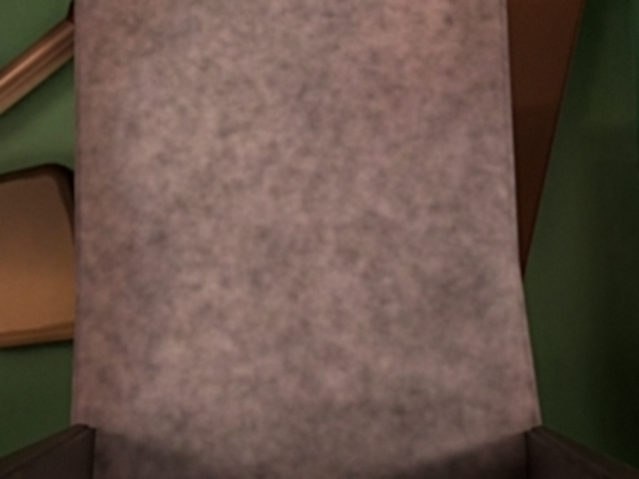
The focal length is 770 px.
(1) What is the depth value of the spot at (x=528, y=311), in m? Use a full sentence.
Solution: The spot at (x=528, y=311) is at a depth of 0.248 m.
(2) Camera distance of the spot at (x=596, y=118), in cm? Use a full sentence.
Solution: The camera sees the spot at (x=596, y=118) at a depth of 25.2 cm.
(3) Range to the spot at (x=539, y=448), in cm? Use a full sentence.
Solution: The camera is separated from the spot at (x=539, y=448) by 10.2 cm.
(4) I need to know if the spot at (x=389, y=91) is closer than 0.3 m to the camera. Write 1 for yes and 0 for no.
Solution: 1
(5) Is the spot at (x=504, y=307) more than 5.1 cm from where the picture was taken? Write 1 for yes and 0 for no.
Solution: 1
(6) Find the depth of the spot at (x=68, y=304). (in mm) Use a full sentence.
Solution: The distance between the lens and the spot at (x=68, y=304) is 228 mm.
